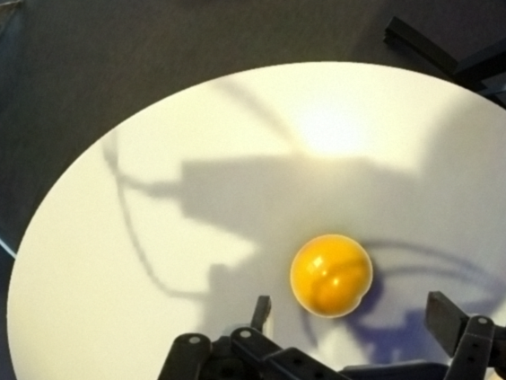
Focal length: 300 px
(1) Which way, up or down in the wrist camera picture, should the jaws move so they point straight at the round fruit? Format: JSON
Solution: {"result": "up"}
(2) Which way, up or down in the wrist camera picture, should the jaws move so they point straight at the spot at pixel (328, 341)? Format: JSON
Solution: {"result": "down"}
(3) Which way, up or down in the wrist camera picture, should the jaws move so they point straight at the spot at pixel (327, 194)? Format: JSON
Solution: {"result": "up"}
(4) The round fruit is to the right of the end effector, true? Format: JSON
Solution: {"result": false}
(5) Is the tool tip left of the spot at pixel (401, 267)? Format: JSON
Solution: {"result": true}
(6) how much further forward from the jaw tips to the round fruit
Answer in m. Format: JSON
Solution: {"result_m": 0.030}
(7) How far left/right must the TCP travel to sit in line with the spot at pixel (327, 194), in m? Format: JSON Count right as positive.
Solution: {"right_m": -0.004}
